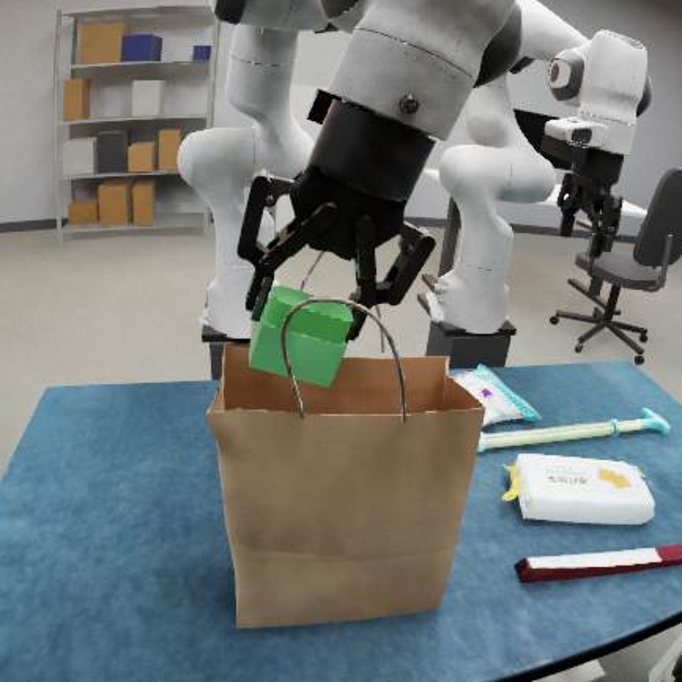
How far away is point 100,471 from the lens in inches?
26.33

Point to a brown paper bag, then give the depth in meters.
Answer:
(333, 498), 0.415 meters

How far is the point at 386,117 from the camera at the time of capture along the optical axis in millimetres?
309

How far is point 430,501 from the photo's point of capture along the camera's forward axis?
430 millimetres

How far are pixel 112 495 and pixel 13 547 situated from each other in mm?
151

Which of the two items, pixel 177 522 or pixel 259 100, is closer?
pixel 177 522

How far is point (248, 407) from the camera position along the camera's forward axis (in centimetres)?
49.5

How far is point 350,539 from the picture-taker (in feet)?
1.434

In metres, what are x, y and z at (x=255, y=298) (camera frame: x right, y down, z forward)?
(-0.062, -0.031, 0.385)

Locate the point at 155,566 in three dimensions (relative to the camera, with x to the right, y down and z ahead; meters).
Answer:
(-0.214, 0.247, 0.541)

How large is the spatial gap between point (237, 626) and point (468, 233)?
851 mm

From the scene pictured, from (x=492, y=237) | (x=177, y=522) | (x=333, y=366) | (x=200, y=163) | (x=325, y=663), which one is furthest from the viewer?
(x=492, y=237)

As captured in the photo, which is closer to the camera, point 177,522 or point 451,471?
point 451,471

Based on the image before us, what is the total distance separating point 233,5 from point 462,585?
780 millimetres

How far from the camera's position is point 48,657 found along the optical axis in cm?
41.4

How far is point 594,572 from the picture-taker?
53.8 cm

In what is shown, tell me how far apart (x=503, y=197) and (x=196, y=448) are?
0.742m

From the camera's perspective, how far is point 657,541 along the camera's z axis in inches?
23.18
